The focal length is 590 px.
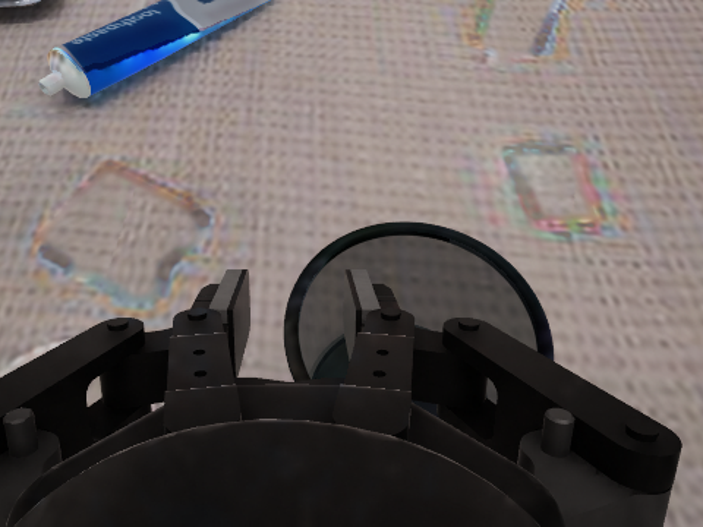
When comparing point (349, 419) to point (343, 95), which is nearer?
point (349, 419)

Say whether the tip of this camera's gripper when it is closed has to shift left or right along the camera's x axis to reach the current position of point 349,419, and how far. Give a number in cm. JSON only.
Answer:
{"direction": "right", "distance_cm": 1.7}

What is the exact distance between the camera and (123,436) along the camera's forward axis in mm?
99

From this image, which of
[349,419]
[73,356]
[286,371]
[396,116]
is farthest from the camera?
[396,116]

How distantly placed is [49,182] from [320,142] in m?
0.162

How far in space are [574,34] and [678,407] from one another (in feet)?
0.889

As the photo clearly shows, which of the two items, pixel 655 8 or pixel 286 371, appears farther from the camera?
pixel 655 8

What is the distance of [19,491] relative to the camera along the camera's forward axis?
0.308ft

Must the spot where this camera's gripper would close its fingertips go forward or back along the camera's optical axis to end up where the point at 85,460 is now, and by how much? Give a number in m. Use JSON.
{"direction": "back", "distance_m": 0.095}

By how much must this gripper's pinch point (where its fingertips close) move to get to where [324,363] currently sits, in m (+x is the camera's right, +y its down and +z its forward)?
(0.004, 0.035, 0.094)

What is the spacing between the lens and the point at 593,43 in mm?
427

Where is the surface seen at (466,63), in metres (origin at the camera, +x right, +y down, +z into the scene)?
(0.078, -0.136, 0.408)

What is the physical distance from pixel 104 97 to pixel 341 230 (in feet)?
0.603

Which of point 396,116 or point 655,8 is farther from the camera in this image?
point 655,8

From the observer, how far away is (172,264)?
0.309m

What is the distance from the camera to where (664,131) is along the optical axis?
1.262ft

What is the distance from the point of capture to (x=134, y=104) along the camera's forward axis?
1.213 ft

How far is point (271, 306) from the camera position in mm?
300

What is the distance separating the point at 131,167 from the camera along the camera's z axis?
0.342m

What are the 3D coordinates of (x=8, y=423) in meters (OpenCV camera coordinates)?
(-0.061, 0.028, 0.100)

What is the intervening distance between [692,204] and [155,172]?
0.311 m

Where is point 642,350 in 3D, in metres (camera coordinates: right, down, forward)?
(0.142, 0.043, 0.302)

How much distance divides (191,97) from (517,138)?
209 millimetres

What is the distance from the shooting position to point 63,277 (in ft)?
0.985

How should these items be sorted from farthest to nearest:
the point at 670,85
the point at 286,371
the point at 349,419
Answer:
1. the point at 670,85
2. the point at 286,371
3. the point at 349,419

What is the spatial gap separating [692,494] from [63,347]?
0.265 meters

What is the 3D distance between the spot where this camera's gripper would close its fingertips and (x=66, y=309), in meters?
0.165
